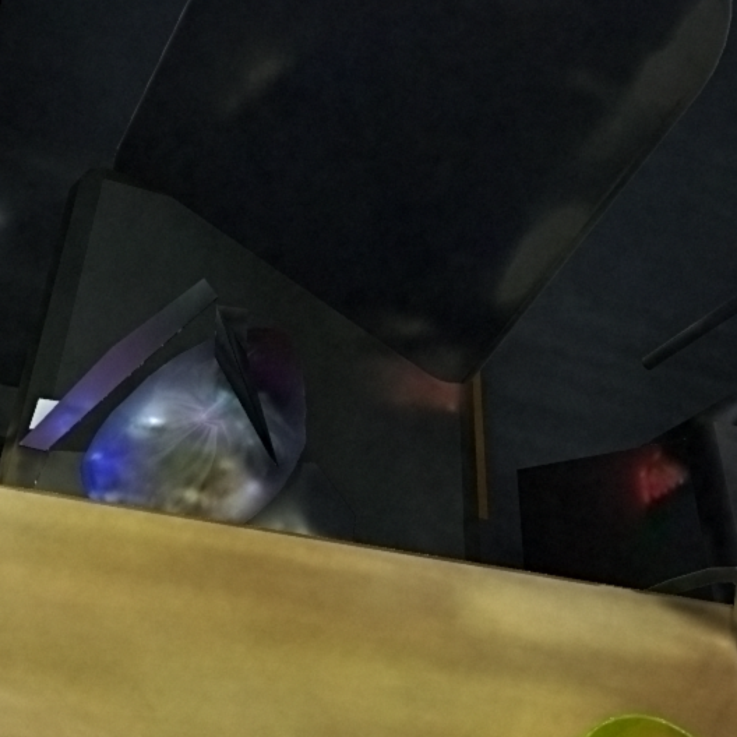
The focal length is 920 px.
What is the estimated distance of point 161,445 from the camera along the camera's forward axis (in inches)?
27.21

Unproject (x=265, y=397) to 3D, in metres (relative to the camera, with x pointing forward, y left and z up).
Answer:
(0.748, 0.084, -0.023)

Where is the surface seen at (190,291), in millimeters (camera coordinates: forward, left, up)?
(723, 141, 61)

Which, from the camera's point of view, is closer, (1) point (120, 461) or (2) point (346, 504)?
(1) point (120, 461)

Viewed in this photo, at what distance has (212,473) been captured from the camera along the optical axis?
0.697 metres

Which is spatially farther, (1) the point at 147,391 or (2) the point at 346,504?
(2) the point at 346,504

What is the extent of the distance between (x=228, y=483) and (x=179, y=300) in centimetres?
14.8

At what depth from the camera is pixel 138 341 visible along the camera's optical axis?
0.708 metres

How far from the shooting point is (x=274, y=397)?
0.752 m

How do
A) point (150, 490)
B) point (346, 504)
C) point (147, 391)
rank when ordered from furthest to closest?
point (346, 504) > point (147, 391) > point (150, 490)

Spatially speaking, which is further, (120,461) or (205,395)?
(205,395)

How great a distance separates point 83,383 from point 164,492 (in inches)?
4.00

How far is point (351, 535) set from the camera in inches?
29.82

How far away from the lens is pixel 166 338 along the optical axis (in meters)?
0.712

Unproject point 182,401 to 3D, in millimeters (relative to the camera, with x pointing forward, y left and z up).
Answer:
(718, 146, -26)

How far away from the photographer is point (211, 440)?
0.709m

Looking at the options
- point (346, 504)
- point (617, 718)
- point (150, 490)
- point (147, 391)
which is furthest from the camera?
point (346, 504)

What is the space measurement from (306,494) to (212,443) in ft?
0.323

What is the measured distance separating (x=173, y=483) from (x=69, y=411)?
9.3 centimetres

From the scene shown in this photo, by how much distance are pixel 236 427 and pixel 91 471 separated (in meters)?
0.115

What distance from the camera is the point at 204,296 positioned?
722 mm

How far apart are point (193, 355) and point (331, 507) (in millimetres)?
170

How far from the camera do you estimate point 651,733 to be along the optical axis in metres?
0.500
